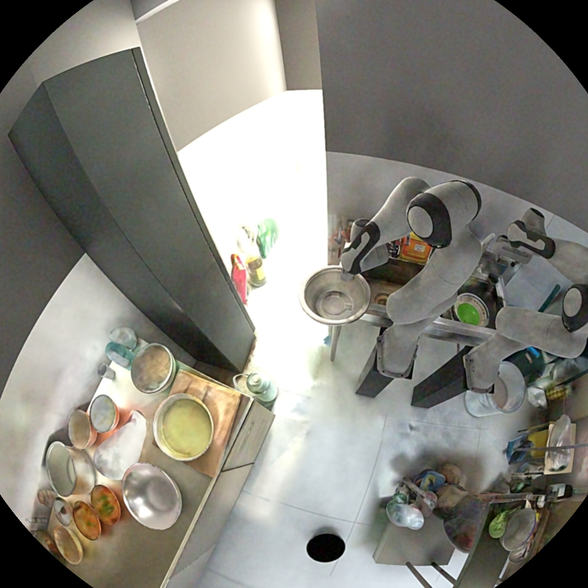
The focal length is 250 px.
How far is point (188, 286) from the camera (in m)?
1.004
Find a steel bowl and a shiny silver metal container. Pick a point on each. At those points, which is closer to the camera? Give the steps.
Steel bowl: at (334, 307), depth ≈ 109.0 cm
Shiny silver metal container: at (142, 496), depth ≈ 64.5 cm
Depths: 64.5 < 109.0
Closer: shiny silver metal container
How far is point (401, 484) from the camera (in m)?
1.116
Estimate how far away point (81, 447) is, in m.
0.683
